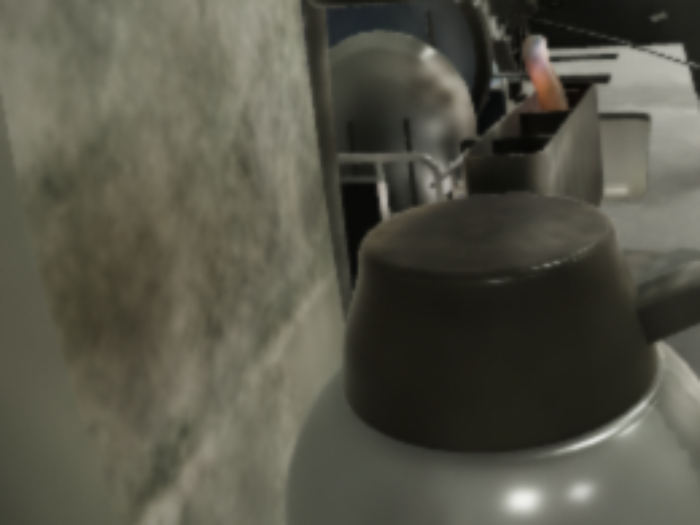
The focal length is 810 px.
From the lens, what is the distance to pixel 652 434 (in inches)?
8.92

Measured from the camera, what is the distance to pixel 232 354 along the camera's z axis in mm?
300

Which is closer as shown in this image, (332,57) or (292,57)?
(292,57)

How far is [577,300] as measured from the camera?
0.731 feet

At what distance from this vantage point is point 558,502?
214mm

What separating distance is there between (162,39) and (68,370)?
0.110 meters

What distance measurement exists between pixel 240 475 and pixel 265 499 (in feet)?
0.077

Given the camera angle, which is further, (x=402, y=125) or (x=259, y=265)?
(x=402, y=125)

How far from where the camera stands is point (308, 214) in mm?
361

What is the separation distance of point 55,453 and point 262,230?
0.424ft

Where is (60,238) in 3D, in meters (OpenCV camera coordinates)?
(-0.080, -0.005, 0.214)

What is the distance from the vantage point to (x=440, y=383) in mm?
226

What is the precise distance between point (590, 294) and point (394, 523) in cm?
8.8

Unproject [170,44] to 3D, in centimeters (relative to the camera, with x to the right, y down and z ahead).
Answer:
(-6.1, -7.1, 25.8)

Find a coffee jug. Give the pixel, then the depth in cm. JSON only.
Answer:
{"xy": [518, 380], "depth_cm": 21.9}

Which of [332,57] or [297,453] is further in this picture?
[332,57]

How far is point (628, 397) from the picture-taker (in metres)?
0.230

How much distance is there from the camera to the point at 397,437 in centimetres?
23.8
